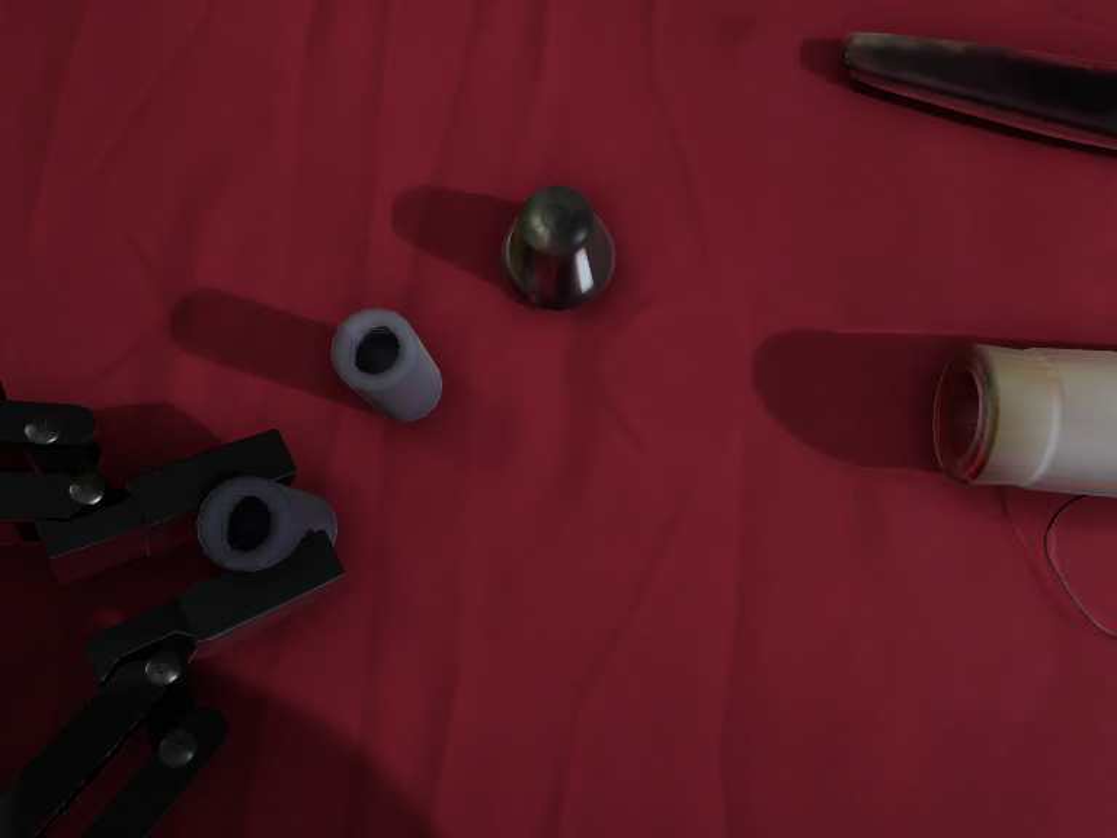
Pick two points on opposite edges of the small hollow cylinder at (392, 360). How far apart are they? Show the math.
Real size ~ 1.2 cm
Edge pixels: (359, 394), (417, 336)
Size in pixels = sqrt((417 - 359)**2 + (394 - 336)**2) = 82 px
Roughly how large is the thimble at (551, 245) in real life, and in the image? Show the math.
Real size ~ 2.0 cm
Edge pixels: (512, 223), (609, 280)
Size in pixels = sqrt((609 - 512)**2 + (280 - 223)**2) = 113 px
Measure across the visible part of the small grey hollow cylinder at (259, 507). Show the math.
Real size ~ 1.3 cm
Edge pixels: (249, 476), (278, 562)
Size in pixels = sqrt((278 - 249)**2 + (562 - 476)**2) = 91 px
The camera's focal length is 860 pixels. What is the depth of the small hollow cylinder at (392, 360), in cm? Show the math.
Depth = focal length * real size / size in pixels = 860 * 1.2 / 82 = 12.6 cm
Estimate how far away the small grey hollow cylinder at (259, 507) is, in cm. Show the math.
Depth = focal length * real size / size in pixels = 860 * 1.3 / 91 = 12.3 cm
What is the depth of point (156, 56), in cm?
15.8
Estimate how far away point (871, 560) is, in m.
0.140
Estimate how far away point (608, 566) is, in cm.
14.0
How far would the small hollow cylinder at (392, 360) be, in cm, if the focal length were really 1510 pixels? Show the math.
Depth = focal length * real size / size in pixels = 1510 * 1.2 / 82 = 22.1 cm
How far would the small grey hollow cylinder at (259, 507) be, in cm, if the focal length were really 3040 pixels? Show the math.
Depth = focal length * real size / size in pixels = 3040 * 1.3 / 91 = 43.4 cm
